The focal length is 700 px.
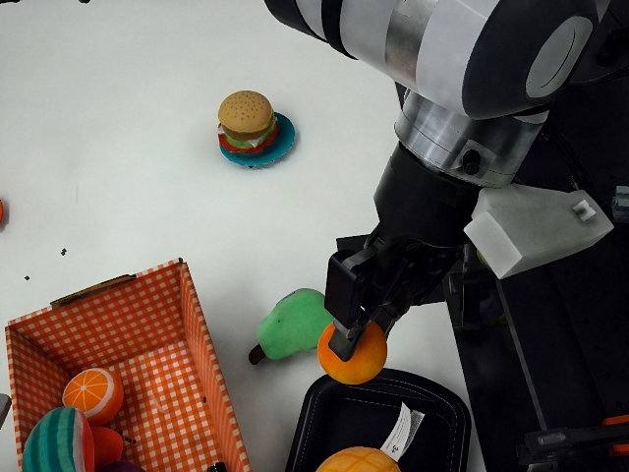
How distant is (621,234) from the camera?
0.64 meters

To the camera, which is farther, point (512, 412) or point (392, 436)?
point (512, 412)

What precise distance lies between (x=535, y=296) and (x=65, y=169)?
24.55 inches

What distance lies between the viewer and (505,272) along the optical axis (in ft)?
1.31

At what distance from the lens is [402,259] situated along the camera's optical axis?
49.9 centimetres

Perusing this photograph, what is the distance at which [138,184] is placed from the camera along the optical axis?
2.928 feet

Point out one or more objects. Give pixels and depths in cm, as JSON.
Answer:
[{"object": "plush orange", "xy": [362, 365], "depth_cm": 54.7}, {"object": "toy hamburger", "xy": [257, 116], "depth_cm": 84.9}]

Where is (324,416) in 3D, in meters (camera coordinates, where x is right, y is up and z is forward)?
(0.010, -0.173, 0.670)

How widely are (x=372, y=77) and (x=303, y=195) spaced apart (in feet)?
0.74

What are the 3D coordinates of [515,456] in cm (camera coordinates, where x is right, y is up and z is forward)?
(39.8, -43.6, 138.0)

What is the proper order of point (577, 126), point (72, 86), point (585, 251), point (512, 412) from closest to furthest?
point (585, 251), point (577, 126), point (72, 86), point (512, 412)

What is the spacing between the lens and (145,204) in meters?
0.87

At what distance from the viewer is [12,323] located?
0.66 m

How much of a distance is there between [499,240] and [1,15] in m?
1.07

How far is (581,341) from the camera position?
58.5 centimetres

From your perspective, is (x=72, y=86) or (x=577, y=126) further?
(x=72, y=86)

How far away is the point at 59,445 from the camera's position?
1.819 feet

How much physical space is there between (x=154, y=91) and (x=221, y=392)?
1.813 ft
